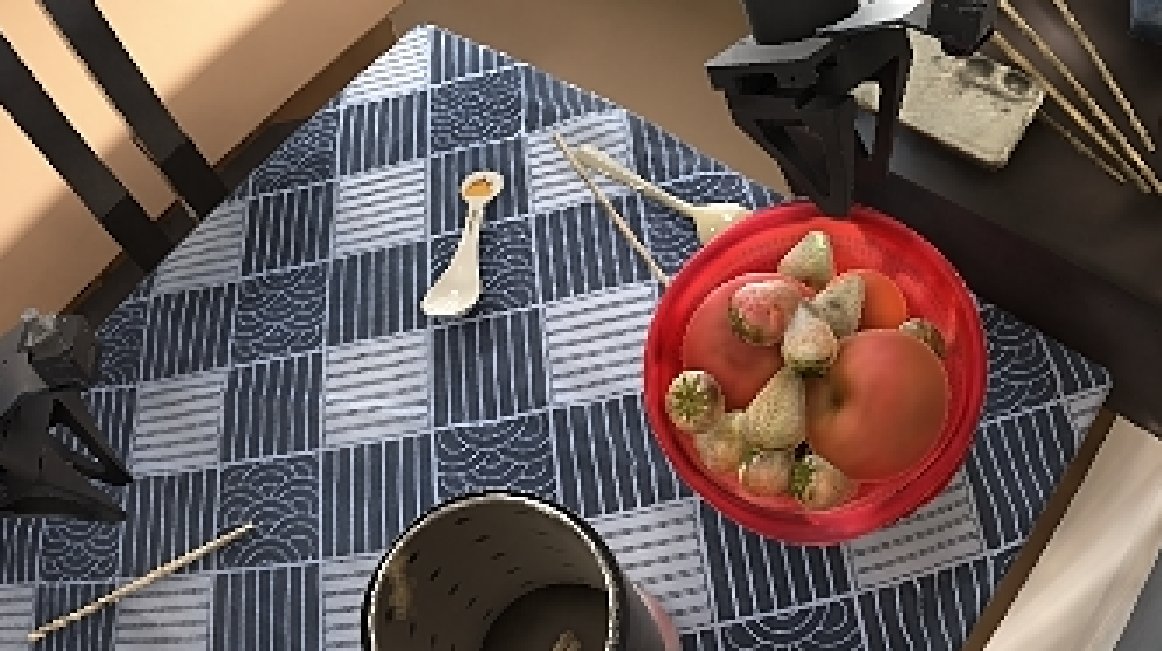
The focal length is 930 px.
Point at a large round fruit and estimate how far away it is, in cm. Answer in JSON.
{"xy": [908, 393], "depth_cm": 42.5}
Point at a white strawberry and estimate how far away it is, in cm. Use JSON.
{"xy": [771, 411], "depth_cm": 44.7}
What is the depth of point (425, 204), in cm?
67.5
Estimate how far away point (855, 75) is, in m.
0.437
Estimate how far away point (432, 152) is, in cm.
70.5
